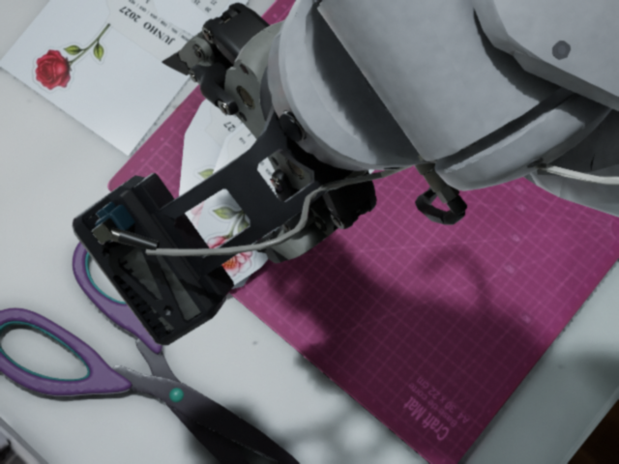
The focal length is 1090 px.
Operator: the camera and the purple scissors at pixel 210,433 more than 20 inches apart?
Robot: Yes.
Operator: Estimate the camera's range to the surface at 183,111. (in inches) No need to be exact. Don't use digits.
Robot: Thirty inches.
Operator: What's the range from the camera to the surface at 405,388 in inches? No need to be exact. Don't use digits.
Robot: Twenty-nine inches.
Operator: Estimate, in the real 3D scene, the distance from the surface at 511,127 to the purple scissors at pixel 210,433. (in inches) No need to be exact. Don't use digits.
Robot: Seventeen inches.
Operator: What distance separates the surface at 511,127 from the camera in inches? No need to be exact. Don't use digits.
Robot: Fourteen inches.
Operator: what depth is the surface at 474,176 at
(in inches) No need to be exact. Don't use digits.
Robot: Fourteen inches.
